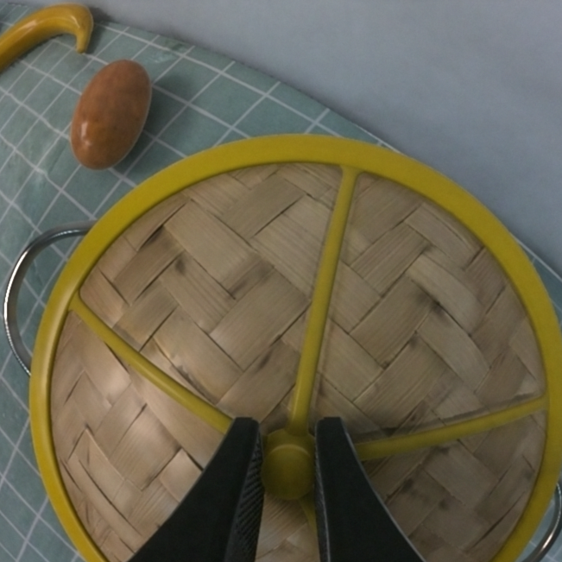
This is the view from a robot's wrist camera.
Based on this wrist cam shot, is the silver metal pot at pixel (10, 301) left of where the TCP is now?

yes

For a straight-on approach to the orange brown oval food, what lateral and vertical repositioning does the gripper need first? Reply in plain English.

To center the orange brown oval food on the tool axis, the gripper moves 12.7 cm to the left and 10.6 cm up.

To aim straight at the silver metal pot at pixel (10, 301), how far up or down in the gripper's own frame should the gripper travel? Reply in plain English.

In the end effector frame, the vertical misalignment between the approach axis and the silver metal pot at pixel (10, 301) is 0.8 cm up.

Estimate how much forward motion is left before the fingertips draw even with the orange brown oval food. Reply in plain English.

Ignoring sideways offset, the orange brown oval food is ahead of the fingertips along the approach axis by 17.4 cm.

